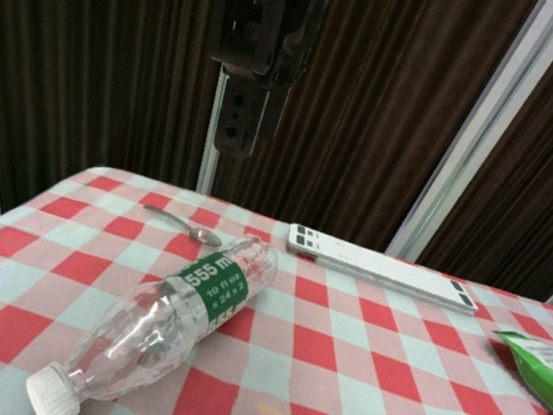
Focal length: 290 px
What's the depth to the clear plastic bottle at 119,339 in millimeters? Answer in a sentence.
The camera is 163 millimetres from the clear plastic bottle at 119,339.

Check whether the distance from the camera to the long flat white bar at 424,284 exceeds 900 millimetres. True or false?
False

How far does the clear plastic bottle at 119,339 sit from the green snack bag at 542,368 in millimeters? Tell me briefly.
About 395 millimetres, straight-line.

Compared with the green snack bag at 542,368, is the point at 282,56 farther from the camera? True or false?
False

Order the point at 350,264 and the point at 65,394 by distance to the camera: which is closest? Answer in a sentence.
The point at 65,394 is closer.

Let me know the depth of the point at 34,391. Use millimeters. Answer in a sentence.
The depth is 137 millimetres.

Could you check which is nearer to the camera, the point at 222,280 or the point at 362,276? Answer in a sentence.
The closer one is the point at 222,280.

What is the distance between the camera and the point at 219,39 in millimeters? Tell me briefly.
114 millimetres.

